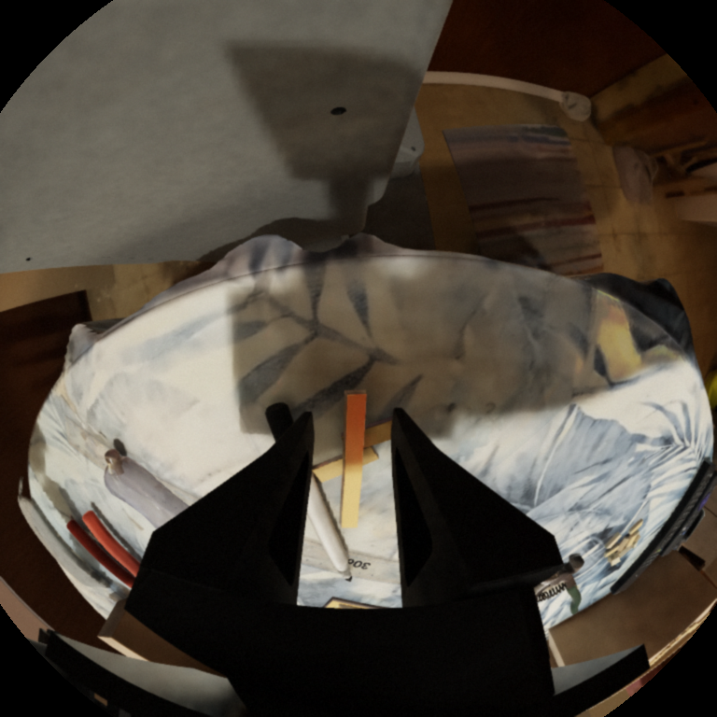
What's the distance from my viewpoint to the red-handled pliers at (114, 546) in cm? Number only.
17.1
So how far is pixel (182, 182) from the tan strip at (356, 452) in cm? Number only.
13.6
What is the distance between the camera and the tan strip at (356, 452) in cm? Number only.
14.1
Camera-to-pixel (182, 182) range in cm? Number only.
7.7
